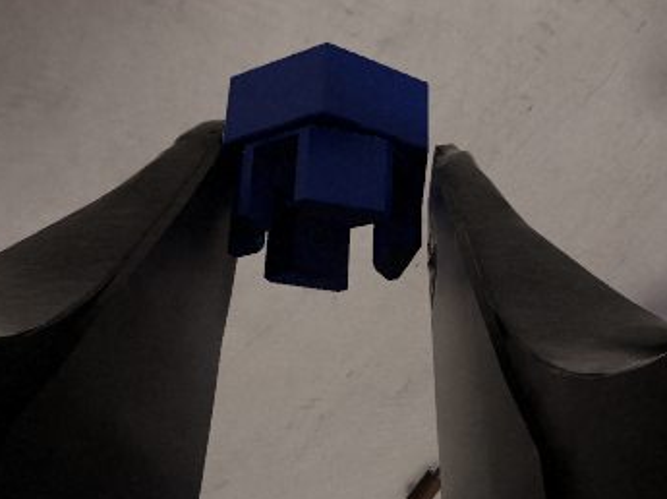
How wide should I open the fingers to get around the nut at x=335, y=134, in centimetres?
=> 2.9 cm
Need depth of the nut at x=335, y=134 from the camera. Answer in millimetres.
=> 123 mm
